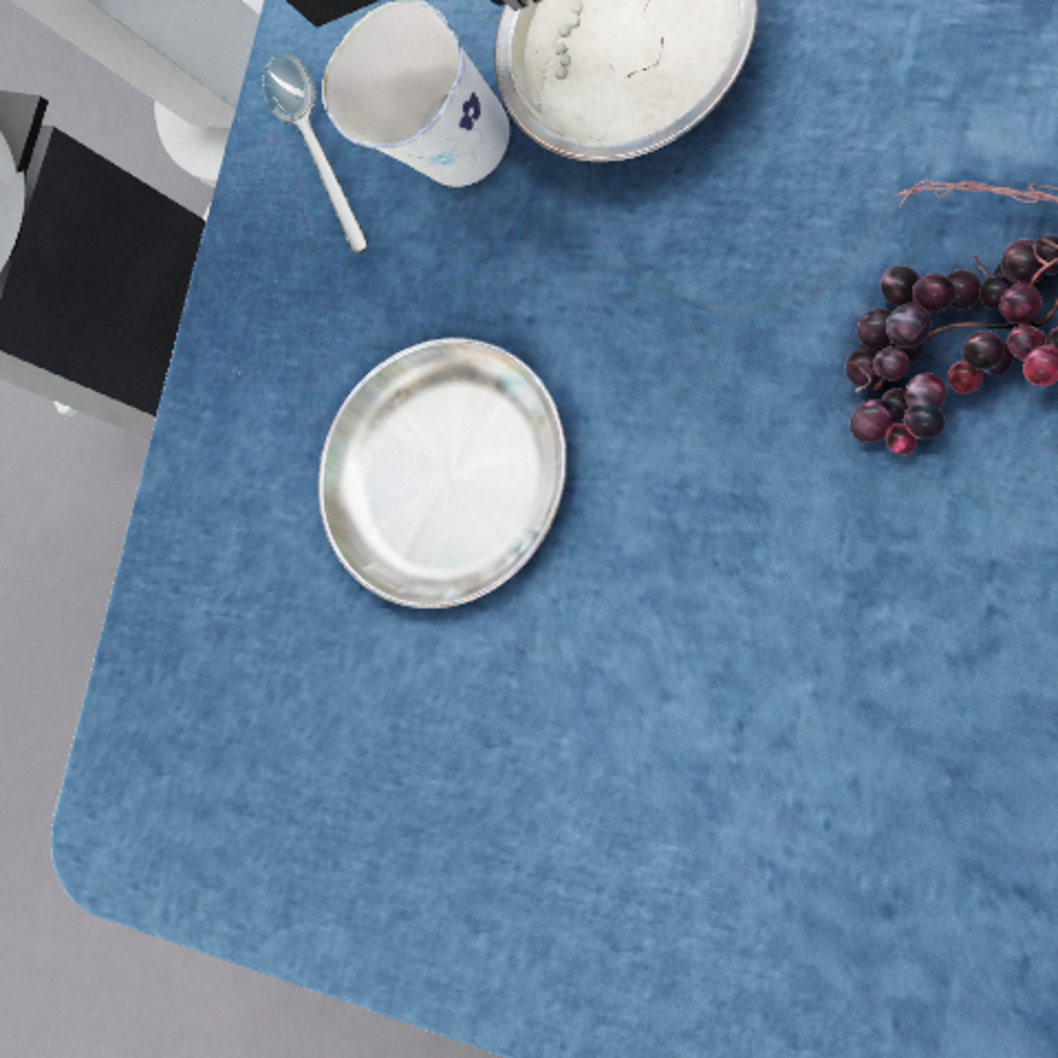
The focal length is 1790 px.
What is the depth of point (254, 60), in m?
1.028
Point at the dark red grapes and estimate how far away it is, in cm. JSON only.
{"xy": [1034, 347], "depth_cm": 77.4}
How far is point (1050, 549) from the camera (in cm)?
78.0
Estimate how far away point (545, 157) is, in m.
0.930
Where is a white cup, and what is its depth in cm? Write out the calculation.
Location: (391, 84)
Edges: (358, 22), (462, 185)
Size in the image = sqrt((462 - 358)**2 + (185 - 22)**2) = 193 px
Actual size ~ 10.0 cm
Depth = focal length * actual size / size in the image = 1790 * 10.0 / 193 = 92.7 cm
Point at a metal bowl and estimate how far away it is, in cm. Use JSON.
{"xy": [516, 84], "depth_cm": 90.3}
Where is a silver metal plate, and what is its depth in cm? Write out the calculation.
Location: (433, 461)
Edges: (443, 339), (443, 607)
Size in the image = 607 - 339 = 268 px
Actual size ~ 14.0 cm
Depth = focal length * actual size / size in the image = 1790 * 14.0 / 268 = 93.5 cm
